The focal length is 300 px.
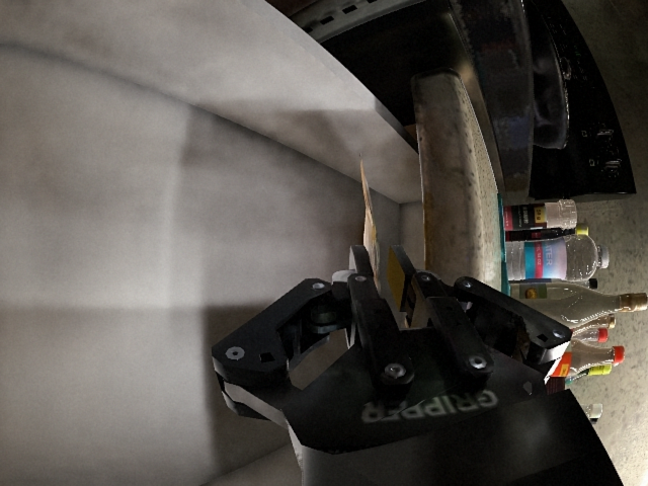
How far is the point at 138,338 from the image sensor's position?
0.398 feet

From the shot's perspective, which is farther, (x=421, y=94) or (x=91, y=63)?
(x=421, y=94)

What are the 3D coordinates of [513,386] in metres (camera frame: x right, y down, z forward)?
(0.058, 0.044, 0.069)

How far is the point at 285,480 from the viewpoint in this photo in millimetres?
147

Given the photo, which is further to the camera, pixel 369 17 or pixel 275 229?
pixel 275 229

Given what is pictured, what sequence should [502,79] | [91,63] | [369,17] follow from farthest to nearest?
[502,79]
[369,17]
[91,63]

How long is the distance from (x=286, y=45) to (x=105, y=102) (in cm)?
9.5

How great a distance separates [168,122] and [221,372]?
13.5 cm

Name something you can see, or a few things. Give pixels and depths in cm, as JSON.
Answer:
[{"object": "clear plastic bottle", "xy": [557, 258], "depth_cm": 39.9}, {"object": "seasoning bottle", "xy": [520, 214], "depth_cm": 41.2}]

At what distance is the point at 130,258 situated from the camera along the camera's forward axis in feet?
0.402

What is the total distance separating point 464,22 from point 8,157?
9.58 inches

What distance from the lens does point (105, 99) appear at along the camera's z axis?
0.357ft

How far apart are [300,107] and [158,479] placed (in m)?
0.236

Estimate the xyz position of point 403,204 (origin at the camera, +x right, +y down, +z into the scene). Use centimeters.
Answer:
(11.0, -5.4, 39.5)

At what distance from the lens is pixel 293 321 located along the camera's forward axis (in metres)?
0.101

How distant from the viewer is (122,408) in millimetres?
106

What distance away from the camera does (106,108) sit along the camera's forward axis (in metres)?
0.110

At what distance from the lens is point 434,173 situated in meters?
0.175
